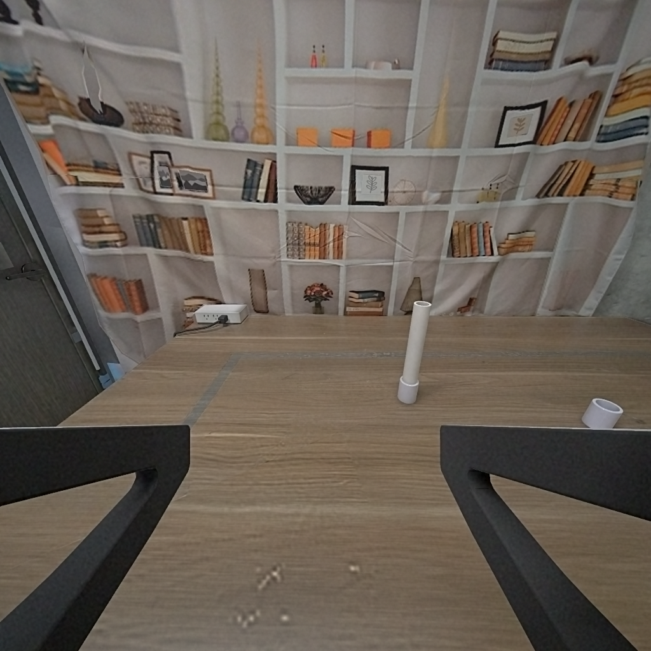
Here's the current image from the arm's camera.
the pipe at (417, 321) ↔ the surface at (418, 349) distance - 5.1cm
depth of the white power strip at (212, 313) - 76.6cm
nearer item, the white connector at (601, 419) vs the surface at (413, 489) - the surface at (413, 489)
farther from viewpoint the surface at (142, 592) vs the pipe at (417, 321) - the pipe at (417, 321)
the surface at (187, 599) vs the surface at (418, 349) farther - the surface at (418, 349)
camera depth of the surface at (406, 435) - 37.9cm
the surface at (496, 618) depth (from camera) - 20.5cm
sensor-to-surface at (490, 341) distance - 66.1cm
